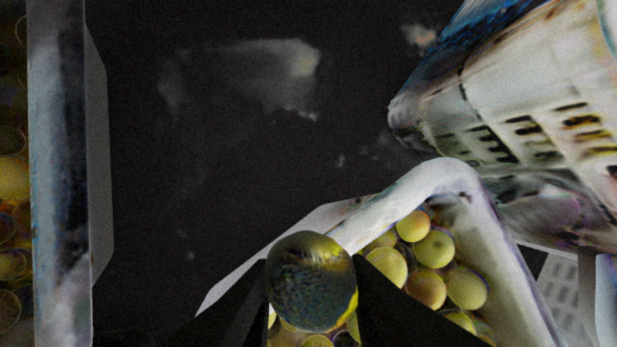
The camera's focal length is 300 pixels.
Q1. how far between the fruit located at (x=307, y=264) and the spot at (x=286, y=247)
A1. About 0.010 m.

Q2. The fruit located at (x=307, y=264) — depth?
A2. About 0.095 m.

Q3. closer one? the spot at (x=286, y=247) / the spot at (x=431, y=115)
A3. The spot at (x=286, y=247).

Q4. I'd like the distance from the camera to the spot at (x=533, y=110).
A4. About 0.253 m.

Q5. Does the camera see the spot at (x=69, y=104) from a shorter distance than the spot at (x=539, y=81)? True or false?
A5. True.

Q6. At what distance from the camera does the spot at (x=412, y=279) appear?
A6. About 0.248 m.

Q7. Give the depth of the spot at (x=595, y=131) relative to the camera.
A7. About 0.231 m.

